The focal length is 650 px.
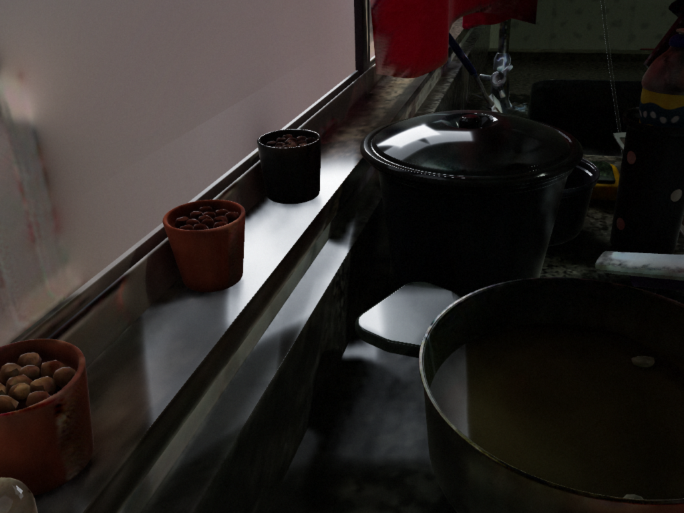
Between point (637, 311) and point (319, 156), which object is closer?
point (637, 311)

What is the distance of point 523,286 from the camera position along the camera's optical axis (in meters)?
0.461

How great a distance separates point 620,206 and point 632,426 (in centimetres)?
36.0

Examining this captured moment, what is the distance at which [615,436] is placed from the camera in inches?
14.54

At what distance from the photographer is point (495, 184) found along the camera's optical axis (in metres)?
0.475

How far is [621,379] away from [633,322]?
0.055m

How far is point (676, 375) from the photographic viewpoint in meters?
0.415

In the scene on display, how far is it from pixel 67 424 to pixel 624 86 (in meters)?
1.445

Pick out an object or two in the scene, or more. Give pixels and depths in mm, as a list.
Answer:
- small black cup [282,165]: 480 mm
- black domed lid [438,154]: 502 mm
- squeegee [494,100]: 1148 mm
- terracotta pot [212,228]: 358 mm

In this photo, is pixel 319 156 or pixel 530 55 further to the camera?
pixel 530 55

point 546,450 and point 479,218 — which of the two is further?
point 479,218

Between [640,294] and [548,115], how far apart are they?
1130 mm

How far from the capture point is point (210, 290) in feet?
1.249

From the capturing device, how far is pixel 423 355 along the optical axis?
389mm

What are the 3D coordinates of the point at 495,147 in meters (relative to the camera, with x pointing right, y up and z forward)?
(0.119, 0.084, 0.502)

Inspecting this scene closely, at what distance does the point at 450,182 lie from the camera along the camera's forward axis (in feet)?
1.572

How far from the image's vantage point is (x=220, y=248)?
14.41 inches

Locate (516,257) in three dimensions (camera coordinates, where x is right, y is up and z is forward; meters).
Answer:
(0.144, -0.001, 0.532)
